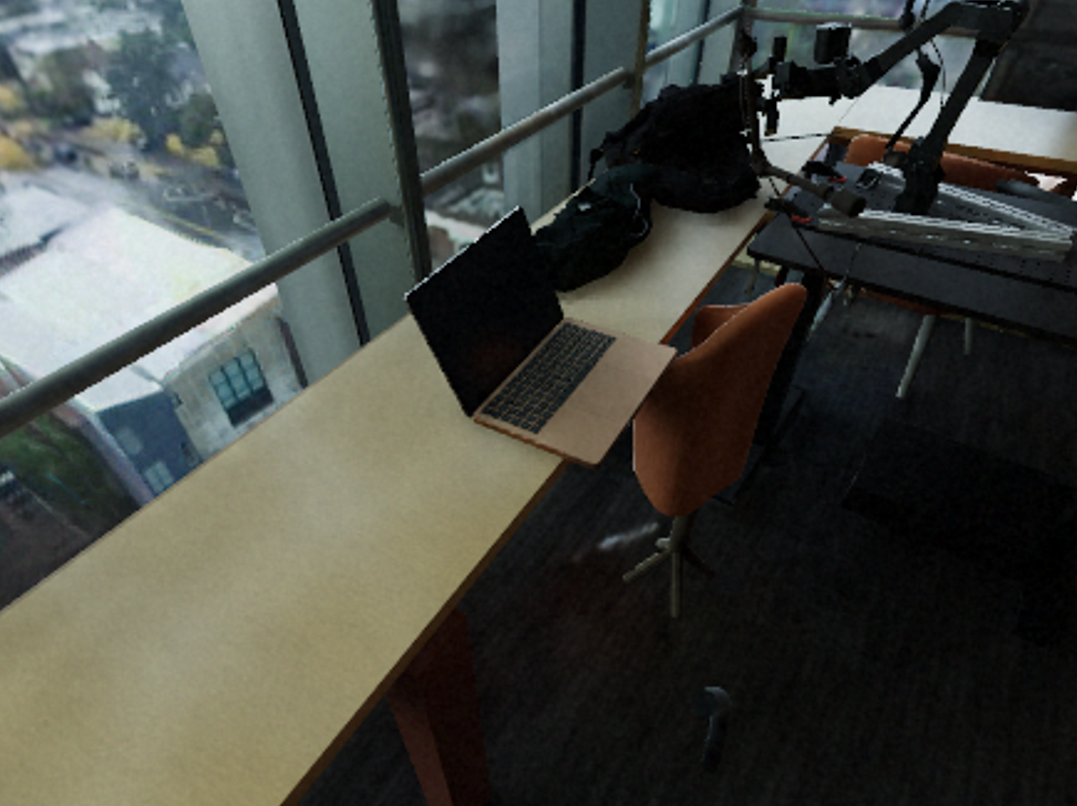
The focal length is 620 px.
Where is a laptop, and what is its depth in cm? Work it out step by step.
Pixel: (462, 316)
Edge pixels: (444, 265), (625, 432)
Span in the image = √((625 − 444)² + (432 − 265)²) = 246 px
Actual span ≈ 37.3 cm
Depth = focal length × actual span / span in the image = 620 × 37.3 / 246 = 94.0 cm
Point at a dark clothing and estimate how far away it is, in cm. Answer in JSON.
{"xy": [584, 224], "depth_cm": 122.8}
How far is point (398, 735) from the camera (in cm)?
137.9
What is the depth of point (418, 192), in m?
1.159
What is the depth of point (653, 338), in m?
1.124
